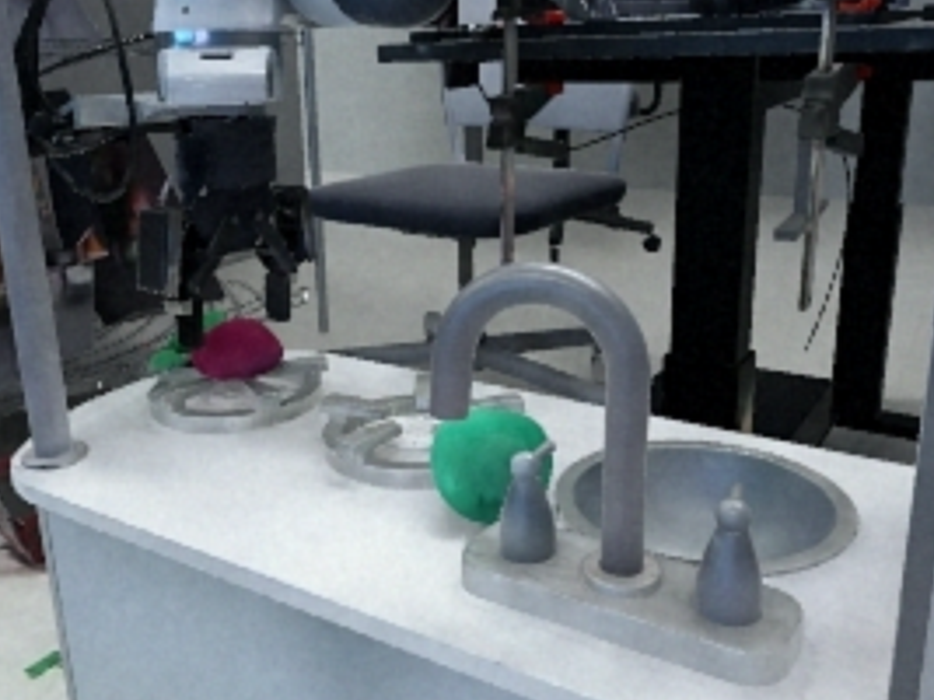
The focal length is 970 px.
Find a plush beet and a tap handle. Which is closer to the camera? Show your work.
Plush beet: pixel (239, 348), depth ≈ 71.1 cm
Tap handle: pixel (519, 537), depth ≈ 47.0 cm
Compare the depths: 47.0 < 71.1
Answer: tap handle
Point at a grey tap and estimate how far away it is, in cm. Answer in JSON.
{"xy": [453, 383], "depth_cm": 44.9}
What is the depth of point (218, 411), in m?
0.692
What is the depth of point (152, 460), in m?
0.645
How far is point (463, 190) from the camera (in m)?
1.619
